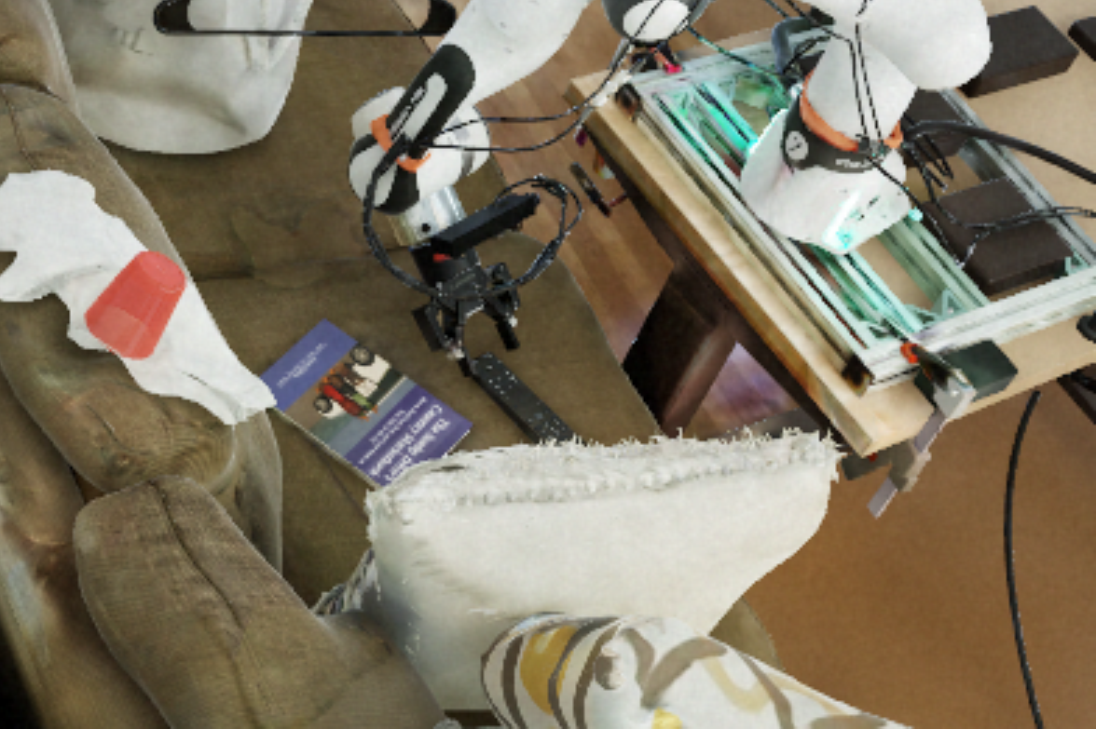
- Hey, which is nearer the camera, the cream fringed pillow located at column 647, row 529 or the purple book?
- That would be the cream fringed pillow.
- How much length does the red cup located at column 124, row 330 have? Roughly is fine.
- Somewhere around 0.1 m.
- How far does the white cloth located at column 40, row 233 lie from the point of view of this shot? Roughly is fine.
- The white cloth located at column 40, row 233 sits about 2.1 m away.
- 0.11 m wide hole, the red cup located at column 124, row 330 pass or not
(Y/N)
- Y.
